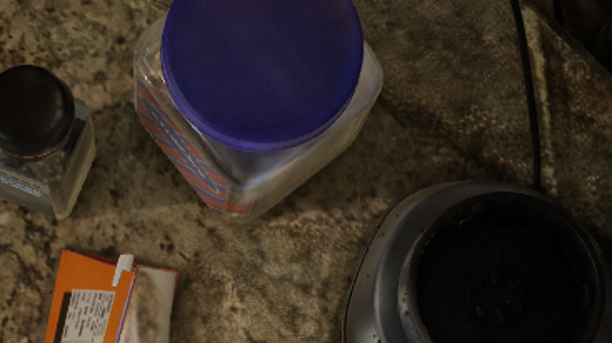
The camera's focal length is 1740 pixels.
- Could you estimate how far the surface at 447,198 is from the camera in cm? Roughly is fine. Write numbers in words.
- One hundred six centimetres.
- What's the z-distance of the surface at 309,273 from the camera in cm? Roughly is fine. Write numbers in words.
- One hundred thirteen centimetres.
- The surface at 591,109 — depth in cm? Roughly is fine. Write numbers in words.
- One hundred sixteen centimetres.
